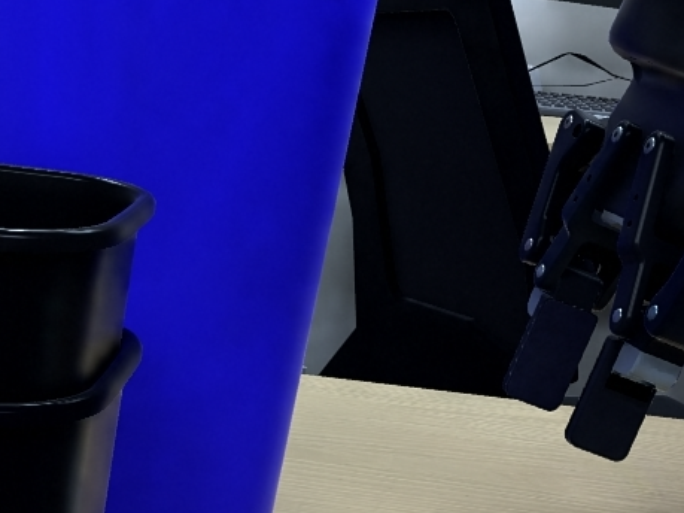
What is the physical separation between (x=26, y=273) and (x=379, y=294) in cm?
158.4

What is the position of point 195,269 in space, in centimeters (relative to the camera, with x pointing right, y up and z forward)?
(-5.7, -0.5, 68.2)

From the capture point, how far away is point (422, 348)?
77.75 inches

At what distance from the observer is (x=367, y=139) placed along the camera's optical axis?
6.436ft

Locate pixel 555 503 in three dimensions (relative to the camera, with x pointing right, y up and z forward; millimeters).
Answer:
(116, -135, 958)

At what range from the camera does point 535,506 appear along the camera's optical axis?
0.949 m

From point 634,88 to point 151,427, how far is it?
23.2 centimetres

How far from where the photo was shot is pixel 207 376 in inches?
27.58

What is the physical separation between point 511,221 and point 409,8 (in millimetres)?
245

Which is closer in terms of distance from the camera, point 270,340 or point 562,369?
point 562,369

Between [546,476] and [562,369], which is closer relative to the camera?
[562,369]

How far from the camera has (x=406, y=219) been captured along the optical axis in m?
1.945

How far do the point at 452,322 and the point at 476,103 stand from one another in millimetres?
279

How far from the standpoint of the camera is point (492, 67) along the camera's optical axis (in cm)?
163.2

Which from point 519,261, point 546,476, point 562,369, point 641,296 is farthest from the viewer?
point 519,261

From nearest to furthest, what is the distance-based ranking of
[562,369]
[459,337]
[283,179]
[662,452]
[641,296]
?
[641,296] < [562,369] < [283,179] < [662,452] < [459,337]

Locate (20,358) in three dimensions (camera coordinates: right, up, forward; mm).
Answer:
(-89, -28, 480)

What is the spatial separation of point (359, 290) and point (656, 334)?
1574 mm

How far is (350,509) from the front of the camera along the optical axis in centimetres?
91.0

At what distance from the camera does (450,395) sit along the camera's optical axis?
3.786ft

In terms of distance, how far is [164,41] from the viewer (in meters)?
0.643

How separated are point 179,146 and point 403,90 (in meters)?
1.211

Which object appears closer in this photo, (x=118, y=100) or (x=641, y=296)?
(x=641, y=296)
